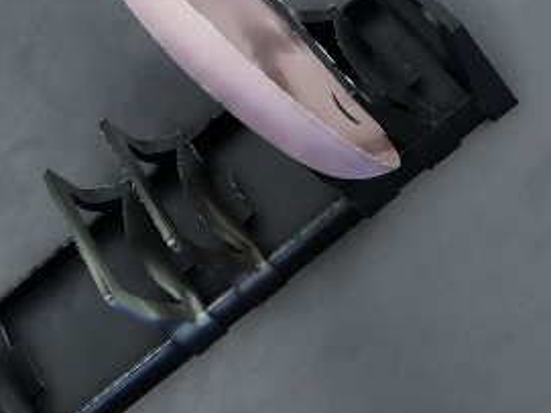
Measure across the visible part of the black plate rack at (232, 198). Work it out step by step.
Actual span ≈ 13.2 cm
Edges: (99, 120), (261, 305)
Span in the image = sqrt((261 - 99)^2 + (305 - 120)^2) = 246 px
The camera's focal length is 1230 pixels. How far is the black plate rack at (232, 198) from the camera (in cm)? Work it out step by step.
Distance = focal length * actual span / span in the image = 1230 * 13.2 / 246 = 66.0 cm
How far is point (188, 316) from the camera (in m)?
0.644
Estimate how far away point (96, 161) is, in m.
0.778
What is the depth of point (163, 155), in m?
0.706
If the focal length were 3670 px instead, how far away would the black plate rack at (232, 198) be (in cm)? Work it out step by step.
Distance = focal length * actual span / span in the image = 3670 * 13.2 / 246 = 196.9 cm
